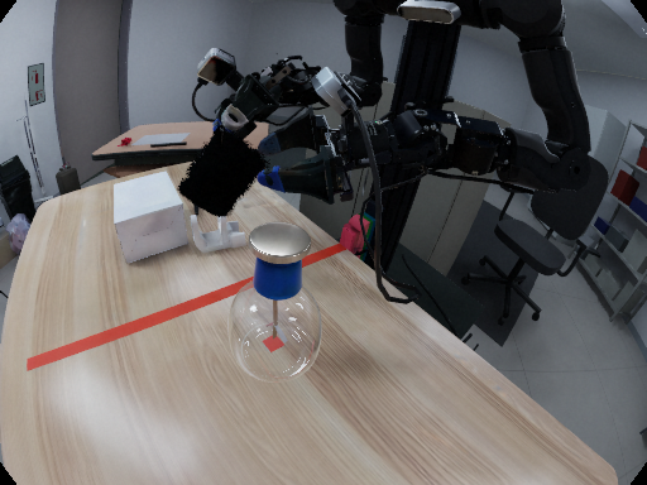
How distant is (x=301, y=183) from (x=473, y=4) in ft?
1.085

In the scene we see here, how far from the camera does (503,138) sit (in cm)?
25.5

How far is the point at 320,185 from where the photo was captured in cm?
28.6

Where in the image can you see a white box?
(156, 224)

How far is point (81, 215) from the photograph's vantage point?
423 mm

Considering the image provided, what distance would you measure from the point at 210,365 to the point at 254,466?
120mm

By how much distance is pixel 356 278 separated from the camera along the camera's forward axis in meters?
0.411

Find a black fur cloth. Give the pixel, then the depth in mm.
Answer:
[214,191], 300 mm

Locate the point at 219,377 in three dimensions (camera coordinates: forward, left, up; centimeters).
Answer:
(24.7, 11.1, -14.3)

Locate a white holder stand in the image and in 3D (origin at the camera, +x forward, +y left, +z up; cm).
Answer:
[214, 243], at (40.6, 17.4, -0.1)

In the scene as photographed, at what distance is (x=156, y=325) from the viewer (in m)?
0.278

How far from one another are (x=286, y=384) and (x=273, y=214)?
0.349 meters

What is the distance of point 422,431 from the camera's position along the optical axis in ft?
0.730

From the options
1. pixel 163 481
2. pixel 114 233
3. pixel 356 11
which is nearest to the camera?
pixel 163 481

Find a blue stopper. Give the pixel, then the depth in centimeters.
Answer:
(273, 267), 19.2 centimeters

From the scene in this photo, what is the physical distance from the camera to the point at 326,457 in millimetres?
195

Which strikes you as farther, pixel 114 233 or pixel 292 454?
pixel 114 233

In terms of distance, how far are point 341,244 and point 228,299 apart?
22.6 cm

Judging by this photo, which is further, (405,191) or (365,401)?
(405,191)

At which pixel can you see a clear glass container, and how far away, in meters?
[287, 345], 0.214 meters

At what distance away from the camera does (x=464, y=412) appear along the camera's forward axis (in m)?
0.240

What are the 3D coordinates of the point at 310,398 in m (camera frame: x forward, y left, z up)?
(0.246, 0.014, -0.161)
